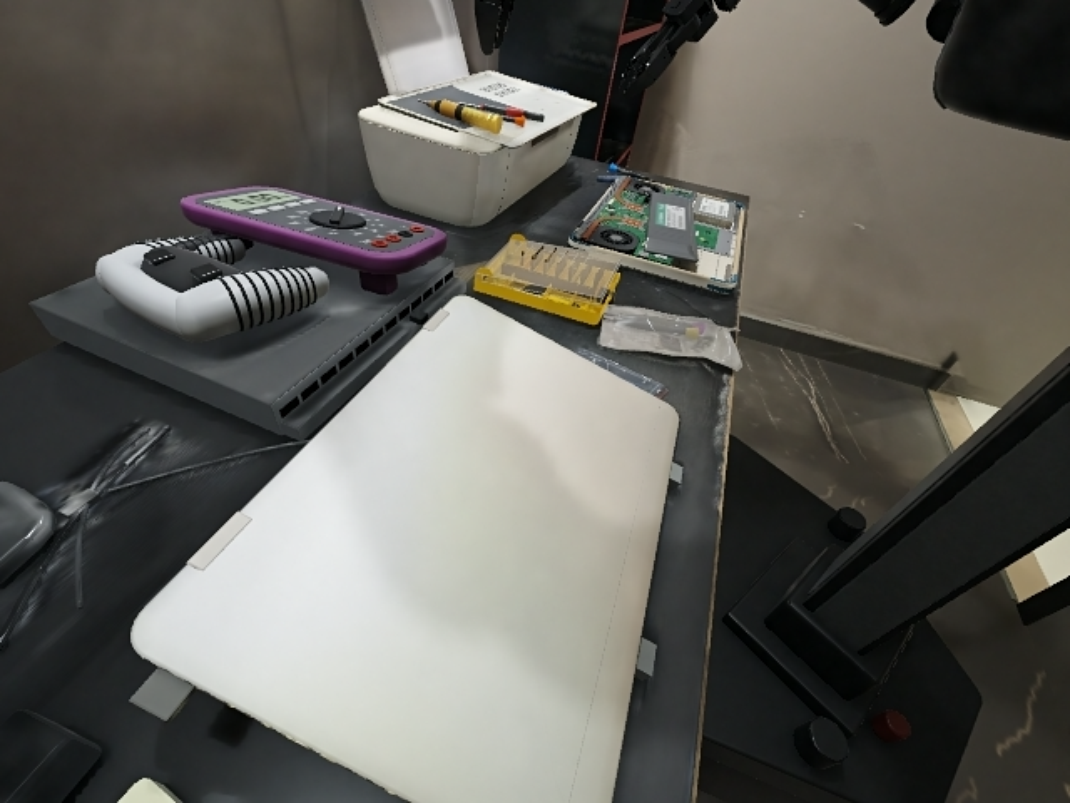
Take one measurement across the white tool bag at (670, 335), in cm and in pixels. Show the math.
Physical span ≈ 14.8 cm
Edges: (601, 323), (737, 347)
Span in pixels = √((737 − 601)² + (347 − 323)²) = 138 px
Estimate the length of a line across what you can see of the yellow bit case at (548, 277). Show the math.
Physical span ≈ 16.1 cm
Edges: (486, 264), (616, 293)
Span in pixels = √((616 − 486)² + (293 − 264)²) = 133 px
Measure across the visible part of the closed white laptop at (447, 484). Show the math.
Physical span ≈ 32.2 cm
Edges: (352, 772), (504, 314)
Span in pixels = √((504 − 352)² + (772 − 314)²) = 483 px
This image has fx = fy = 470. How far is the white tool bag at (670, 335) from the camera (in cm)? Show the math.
Distance = focal length × physical span / span in pixels = 470 × 14.8 / 138 = 50.4 cm
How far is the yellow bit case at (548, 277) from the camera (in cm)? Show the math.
Distance = focal length × physical span / span in pixels = 470 × 16.1 / 133 = 56.9 cm
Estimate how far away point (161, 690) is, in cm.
19.6
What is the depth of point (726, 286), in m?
0.615
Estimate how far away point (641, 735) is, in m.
0.257
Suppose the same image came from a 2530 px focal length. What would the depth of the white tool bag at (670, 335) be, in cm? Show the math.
Distance = focal length × physical span / span in pixels = 2530 × 14.8 / 138 = 271.3 cm
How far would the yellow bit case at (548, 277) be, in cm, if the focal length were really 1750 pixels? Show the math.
Distance = focal length × physical span / span in pixels = 1750 × 16.1 / 133 = 211.8 cm
